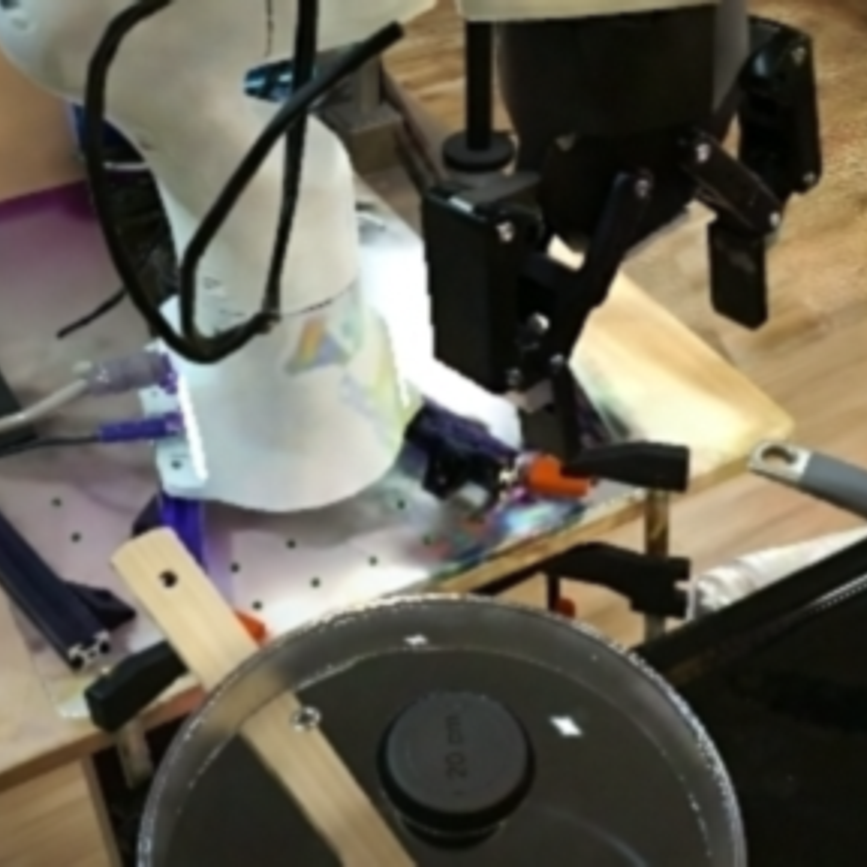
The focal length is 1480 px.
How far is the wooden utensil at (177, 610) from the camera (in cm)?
57.1
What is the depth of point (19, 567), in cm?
93.6
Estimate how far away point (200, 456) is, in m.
0.951
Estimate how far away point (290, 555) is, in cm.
97.0
